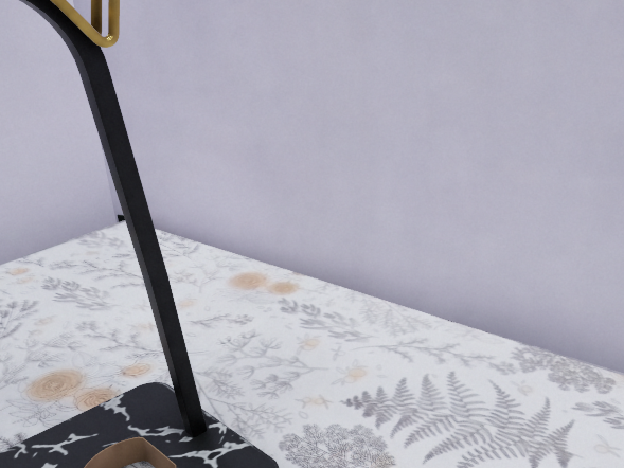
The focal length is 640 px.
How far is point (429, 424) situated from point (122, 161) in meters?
0.25

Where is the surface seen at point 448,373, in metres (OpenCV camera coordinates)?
(0.103, 0.105, 0.468)

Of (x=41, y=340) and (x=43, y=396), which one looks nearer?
(x=43, y=396)

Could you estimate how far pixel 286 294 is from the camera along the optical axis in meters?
0.60

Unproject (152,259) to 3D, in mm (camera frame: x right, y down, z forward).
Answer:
(-80, 14, 340)

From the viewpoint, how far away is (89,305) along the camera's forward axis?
1.995 feet

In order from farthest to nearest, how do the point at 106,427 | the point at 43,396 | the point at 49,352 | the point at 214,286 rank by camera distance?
the point at 214,286
the point at 49,352
the point at 43,396
the point at 106,427

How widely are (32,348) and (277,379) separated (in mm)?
208

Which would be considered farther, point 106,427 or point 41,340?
point 41,340

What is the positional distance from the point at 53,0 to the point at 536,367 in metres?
0.38

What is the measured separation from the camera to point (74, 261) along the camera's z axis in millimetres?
705

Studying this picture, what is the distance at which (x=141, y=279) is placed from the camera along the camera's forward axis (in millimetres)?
655

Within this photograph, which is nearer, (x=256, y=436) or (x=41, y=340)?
(x=256, y=436)

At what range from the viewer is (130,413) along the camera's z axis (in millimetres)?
419

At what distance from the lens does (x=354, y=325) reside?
0.54 meters

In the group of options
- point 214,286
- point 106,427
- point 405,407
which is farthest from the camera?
point 214,286

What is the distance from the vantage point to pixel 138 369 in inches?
19.83

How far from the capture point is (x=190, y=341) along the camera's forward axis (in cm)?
53.7

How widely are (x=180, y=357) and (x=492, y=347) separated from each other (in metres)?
0.25

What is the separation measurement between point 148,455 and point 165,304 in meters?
0.11

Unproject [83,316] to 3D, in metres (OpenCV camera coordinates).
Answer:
(-0.198, 0.074, 0.590)

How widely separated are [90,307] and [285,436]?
268 millimetres

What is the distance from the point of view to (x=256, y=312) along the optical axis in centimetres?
57.5
